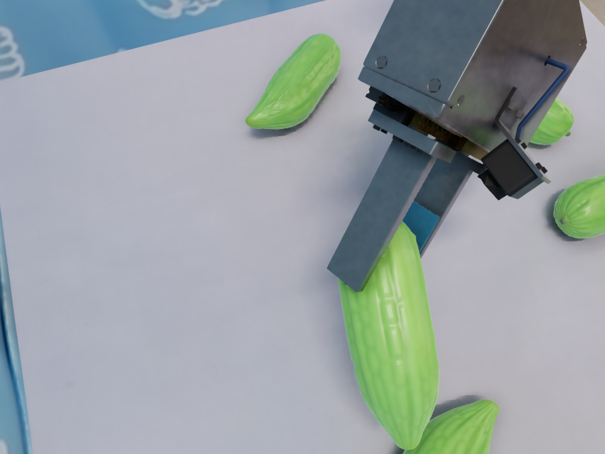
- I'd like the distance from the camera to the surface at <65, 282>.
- 14.8 inches
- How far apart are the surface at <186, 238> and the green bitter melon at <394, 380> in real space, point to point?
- 8.9 inches
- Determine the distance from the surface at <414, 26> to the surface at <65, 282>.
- 13.1 inches
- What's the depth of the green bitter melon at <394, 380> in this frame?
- 9.1 inches
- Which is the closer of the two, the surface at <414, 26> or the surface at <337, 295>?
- The surface at <414, 26>
